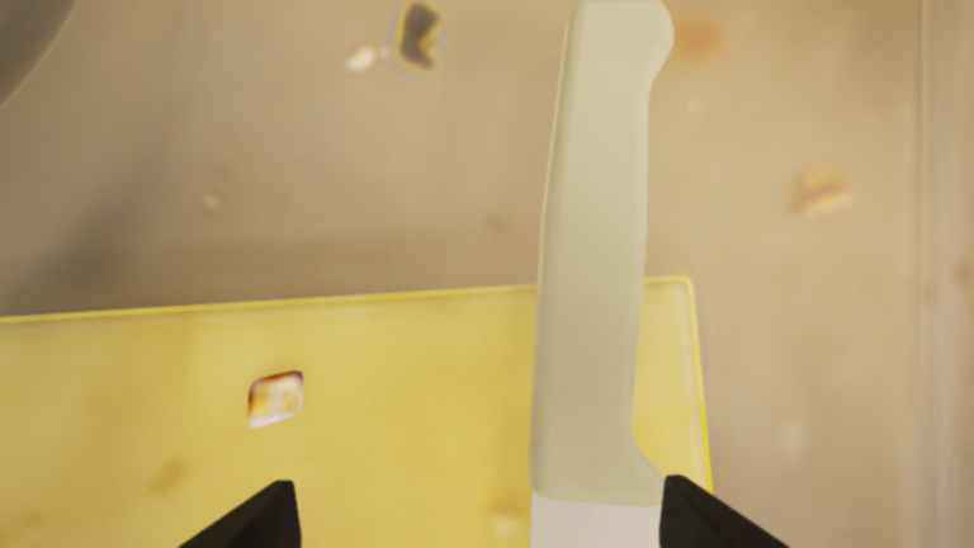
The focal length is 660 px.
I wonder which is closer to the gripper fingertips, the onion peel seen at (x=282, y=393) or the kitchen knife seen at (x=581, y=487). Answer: the kitchen knife
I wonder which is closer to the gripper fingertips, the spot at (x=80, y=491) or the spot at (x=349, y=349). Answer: the spot at (x=349, y=349)
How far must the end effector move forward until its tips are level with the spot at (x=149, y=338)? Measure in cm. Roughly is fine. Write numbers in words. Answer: nine centimetres
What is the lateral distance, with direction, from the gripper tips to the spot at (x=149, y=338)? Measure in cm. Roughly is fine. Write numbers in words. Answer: left ten centimetres
